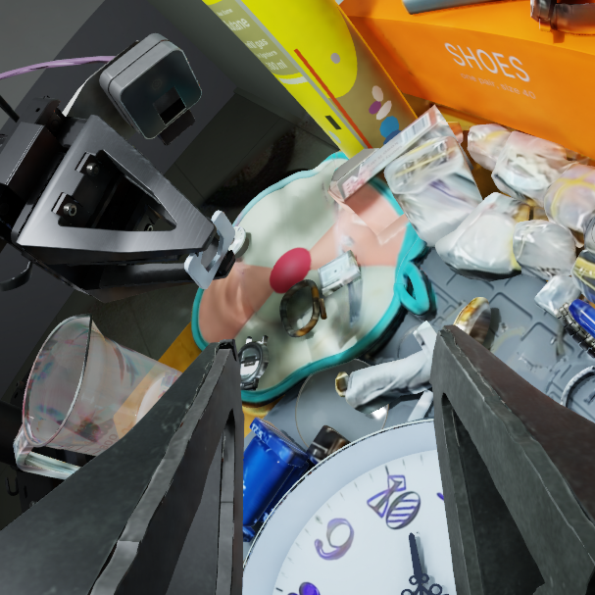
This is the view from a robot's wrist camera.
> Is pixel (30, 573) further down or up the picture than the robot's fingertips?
down
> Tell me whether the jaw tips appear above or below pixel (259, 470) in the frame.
above
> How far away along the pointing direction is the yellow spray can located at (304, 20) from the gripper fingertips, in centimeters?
24 centimeters
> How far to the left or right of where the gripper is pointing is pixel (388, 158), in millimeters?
right 48 millimeters
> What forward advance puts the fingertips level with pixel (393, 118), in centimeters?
27 centimeters
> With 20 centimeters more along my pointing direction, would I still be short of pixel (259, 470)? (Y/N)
N
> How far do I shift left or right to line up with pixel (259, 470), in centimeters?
left 4 centimeters
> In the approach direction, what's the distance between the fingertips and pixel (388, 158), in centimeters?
23 centimeters
